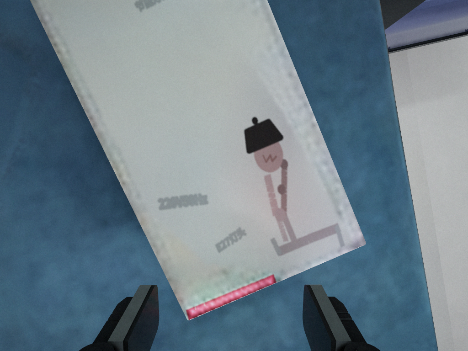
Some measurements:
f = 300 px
The white box near (x=247, y=156) closer than 1.2 inches to the fingertips? Return a boolean.
False
fingertips to the spot at pixel (x=62, y=201) under 10 inches? Return a boolean.
True
How far does the hand have to reach forward to get level with the spot at pixel (x=384, y=112)? Answer in a sentence.
Counting only the direction the gripper points, the spot at pixel (x=384, y=112) is ahead of the jaw tips by 4.9 inches.
The spot at pixel (x=295, y=165), left of the hand or right of it? Answer in a sentence.
Measured against the claw, the spot at pixel (x=295, y=165) lies right.
the move, not forward, that aims the claw at the spot at pixel (x=384, y=112)? Answer in a sentence.
In its own frame, the gripper should go toward the spot at pixel (x=384, y=112) by 4.8 inches right and 3.4 inches up.
From the fingertips, how far forward (along the gripper axis) is the spot at pixel (x=295, y=165)? Answer in a sentence.
The forward distance from the fingertips along the approach axis to the spot at pixel (x=295, y=165) is 1.1 inches.
